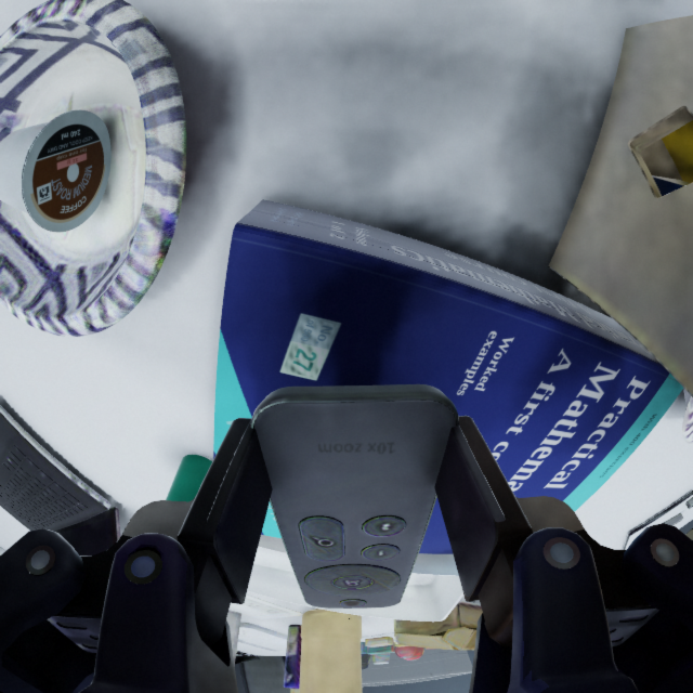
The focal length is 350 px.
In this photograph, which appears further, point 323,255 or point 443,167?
point 443,167

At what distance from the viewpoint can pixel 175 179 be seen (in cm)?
9.5

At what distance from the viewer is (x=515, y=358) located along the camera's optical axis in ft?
0.393

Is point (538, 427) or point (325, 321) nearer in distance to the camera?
point (325, 321)

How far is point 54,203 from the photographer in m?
0.092

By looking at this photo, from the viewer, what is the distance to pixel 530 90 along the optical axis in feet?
0.337

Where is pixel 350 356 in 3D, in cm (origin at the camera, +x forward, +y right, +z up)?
(11.9, 0.1, -0.4)

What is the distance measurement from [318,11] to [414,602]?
411mm

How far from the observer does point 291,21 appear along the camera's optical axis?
9.1cm

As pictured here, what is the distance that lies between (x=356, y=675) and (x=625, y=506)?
16.72 inches

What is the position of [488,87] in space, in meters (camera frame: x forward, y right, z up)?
(0.104, 0.057, 0.104)

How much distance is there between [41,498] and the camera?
26.7 cm

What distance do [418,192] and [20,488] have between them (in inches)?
20.03

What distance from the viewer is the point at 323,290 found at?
106 mm

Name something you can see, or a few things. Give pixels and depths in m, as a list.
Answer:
- coffee pod (31, 166): 0.074 m

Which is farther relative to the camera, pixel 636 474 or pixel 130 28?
pixel 636 474

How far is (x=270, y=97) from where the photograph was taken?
0.109 m

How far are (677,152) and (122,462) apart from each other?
1.326ft
